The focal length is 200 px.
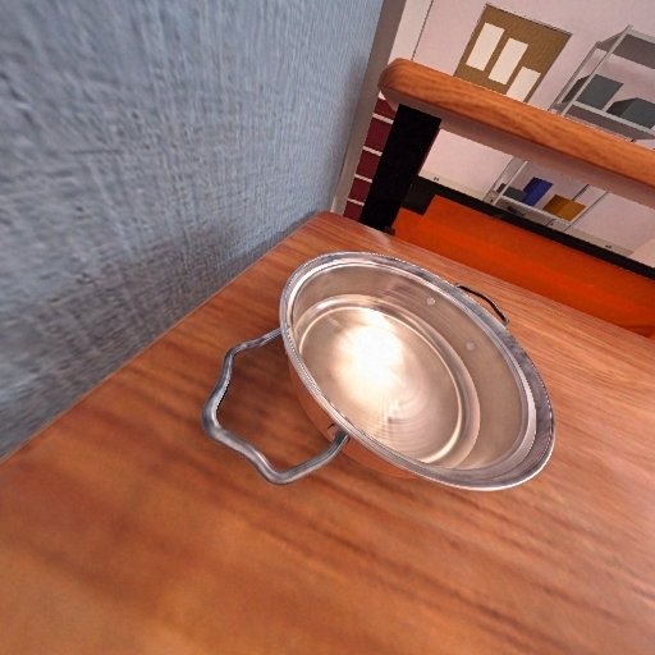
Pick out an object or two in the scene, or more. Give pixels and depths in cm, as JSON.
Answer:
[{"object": "silver metal pot", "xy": [357, 379], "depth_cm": 8.9}]

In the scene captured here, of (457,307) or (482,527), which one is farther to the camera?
(457,307)

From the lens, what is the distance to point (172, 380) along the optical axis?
0.071m

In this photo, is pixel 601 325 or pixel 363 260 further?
pixel 601 325

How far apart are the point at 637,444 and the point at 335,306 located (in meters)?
0.178

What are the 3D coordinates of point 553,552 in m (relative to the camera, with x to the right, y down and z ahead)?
(0.073, 0.073, 0.066)

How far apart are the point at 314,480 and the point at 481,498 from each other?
0.197ft

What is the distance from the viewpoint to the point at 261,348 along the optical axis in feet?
0.289

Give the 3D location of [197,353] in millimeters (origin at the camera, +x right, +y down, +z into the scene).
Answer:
(-51, 10, 79)

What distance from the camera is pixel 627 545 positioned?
0.073 metres

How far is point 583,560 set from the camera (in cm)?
6.7

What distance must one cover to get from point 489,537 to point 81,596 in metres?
0.103

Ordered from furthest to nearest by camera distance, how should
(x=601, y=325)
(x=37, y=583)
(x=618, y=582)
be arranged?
1. (x=601, y=325)
2. (x=618, y=582)
3. (x=37, y=583)

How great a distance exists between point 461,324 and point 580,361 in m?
0.129

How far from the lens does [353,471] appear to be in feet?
0.218

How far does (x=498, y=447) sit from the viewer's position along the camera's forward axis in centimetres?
6.3

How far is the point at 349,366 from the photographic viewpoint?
3.64 inches

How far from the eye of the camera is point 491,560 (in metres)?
0.060
